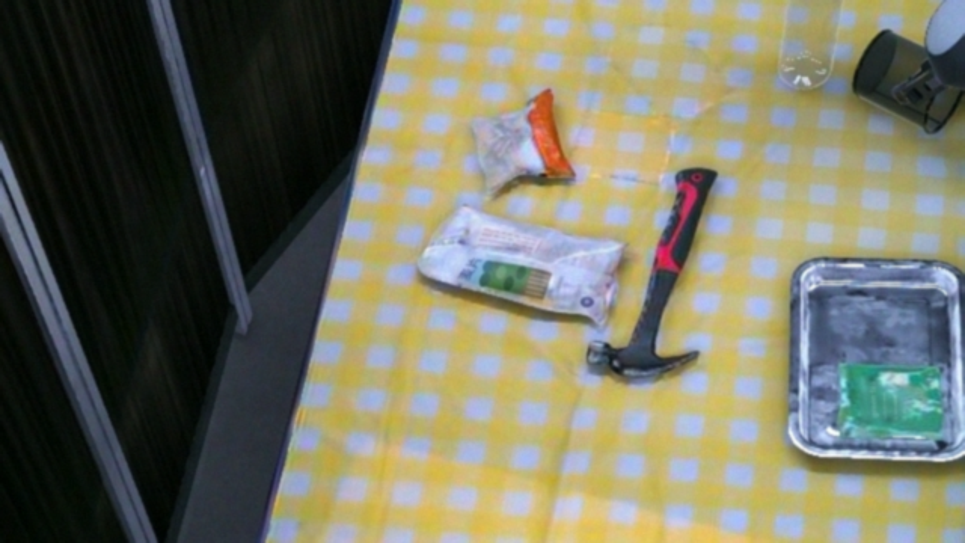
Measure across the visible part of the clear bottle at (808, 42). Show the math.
Actual size ≈ 6.1 cm
Edges: (782, 39), (836, 47)
Size in the image = √((836 − 782)² + (47 − 39)²) = 55 px
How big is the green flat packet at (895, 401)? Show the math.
Actual size ≈ 10.1 cm
Edges: (841, 401), (942, 402)
Size in the image = √((942 − 841)² + (402 − 401)²) = 101 px
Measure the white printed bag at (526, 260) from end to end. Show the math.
Actual size ≈ 21.1 cm
Edges: (432, 236), (618, 284)
Size in the image = √((618 − 432)² + (284 − 236)²) = 192 px
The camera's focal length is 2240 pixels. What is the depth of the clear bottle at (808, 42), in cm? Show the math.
Distance from the camera = focal length × actual size ÷ size in the image = 2240 × 6.1 ÷ 55 = 248.4 cm
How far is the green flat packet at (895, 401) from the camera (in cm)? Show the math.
Distance from the camera = focal length × actual size ÷ size in the image = 2240 × 10.1 ÷ 101 = 224.0 cm
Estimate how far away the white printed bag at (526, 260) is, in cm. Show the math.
Distance from the camera = focal length × actual size ÷ size in the image = 2240 × 21.1 ÷ 192 = 246.2 cm
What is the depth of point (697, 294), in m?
2.384
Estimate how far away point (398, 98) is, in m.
2.584
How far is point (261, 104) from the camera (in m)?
3.118
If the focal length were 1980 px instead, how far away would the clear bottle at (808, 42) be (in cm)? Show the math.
Distance from the camera = focal length × actual size ÷ size in the image = 1980 × 6.1 ÷ 55 = 219.6 cm
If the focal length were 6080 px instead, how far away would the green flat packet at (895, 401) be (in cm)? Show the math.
Distance from the camera = focal length × actual size ÷ size in the image = 6080 × 10.1 ÷ 101 = 608.0 cm
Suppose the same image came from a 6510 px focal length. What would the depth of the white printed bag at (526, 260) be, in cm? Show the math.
Distance from the camera = focal length × actual size ÷ size in the image = 6510 × 21.1 ÷ 192 = 715.4 cm
